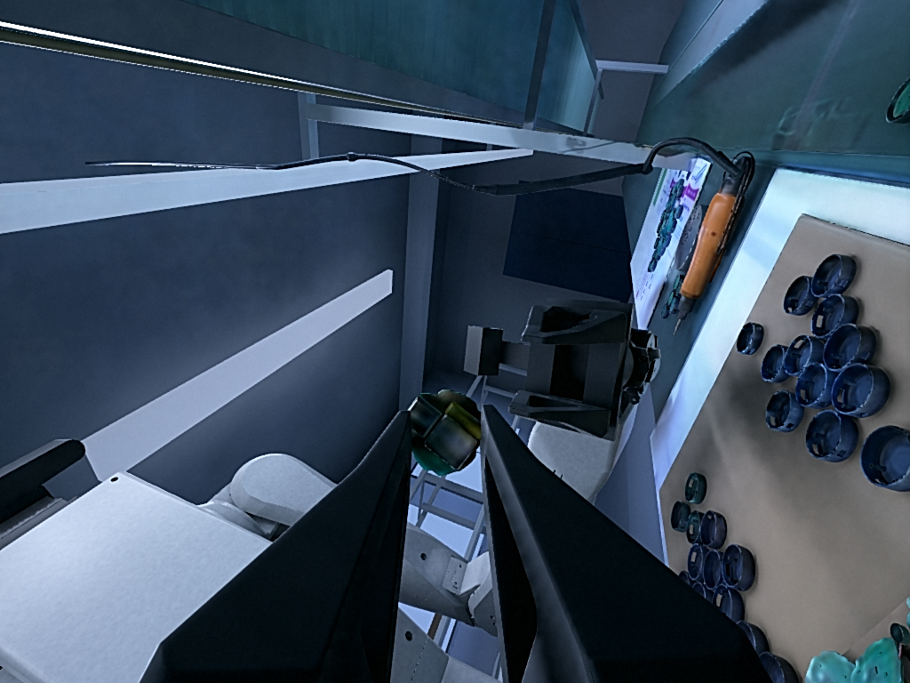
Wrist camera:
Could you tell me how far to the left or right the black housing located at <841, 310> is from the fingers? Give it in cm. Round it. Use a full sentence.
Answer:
Seen from the wrist camera, the black housing located at <841, 310> is offset from the fingertips by 26 cm right.
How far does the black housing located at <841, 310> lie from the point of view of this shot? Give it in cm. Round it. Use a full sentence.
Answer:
In this image, the depth of the black housing located at <841, 310> is roughly 26 cm.
